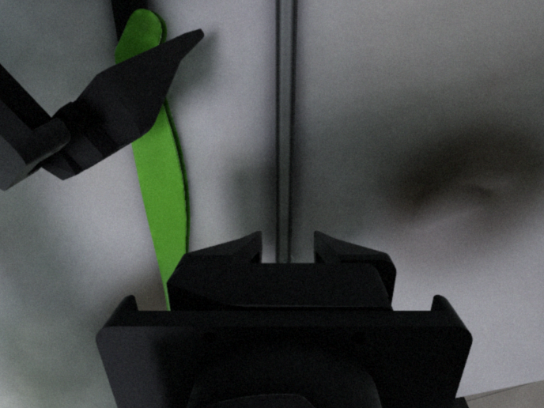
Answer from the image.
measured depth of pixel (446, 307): 0.09 m
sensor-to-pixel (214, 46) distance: 0.18 m
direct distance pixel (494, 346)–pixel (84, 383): 0.39 m
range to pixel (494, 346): 0.26 m
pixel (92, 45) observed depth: 0.19 m
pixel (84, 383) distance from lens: 0.32 m
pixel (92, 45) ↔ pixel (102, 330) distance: 0.17 m
